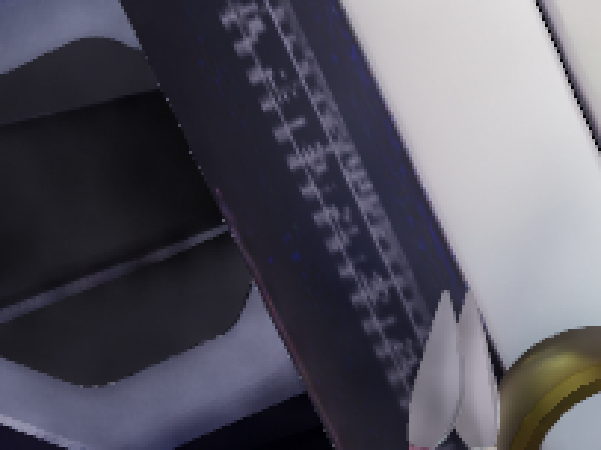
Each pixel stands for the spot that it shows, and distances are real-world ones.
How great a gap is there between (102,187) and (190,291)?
154 mm

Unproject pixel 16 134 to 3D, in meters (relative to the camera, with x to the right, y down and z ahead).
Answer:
(-0.202, -0.064, 0.523)

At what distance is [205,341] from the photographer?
0.649 meters

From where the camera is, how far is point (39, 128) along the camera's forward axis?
53.0cm

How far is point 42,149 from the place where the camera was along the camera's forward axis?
527 mm

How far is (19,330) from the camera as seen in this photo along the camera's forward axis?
68.5 cm

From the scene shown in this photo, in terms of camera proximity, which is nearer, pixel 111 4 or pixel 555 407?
pixel 555 407

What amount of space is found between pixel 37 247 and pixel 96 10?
0.266 m

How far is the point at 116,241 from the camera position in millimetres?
530

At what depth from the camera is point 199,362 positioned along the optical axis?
65.4 cm

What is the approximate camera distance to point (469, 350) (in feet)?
0.440

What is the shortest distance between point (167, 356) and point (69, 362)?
9.8 cm

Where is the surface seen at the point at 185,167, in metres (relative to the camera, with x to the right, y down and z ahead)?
(-0.091, -0.047, 0.563)

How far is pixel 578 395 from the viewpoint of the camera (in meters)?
0.162

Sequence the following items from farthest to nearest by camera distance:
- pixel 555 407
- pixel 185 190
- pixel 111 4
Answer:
pixel 111 4 > pixel 185 190 > pixel 555 407

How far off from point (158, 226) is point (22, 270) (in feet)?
0.327

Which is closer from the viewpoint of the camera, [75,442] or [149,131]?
[149,131]
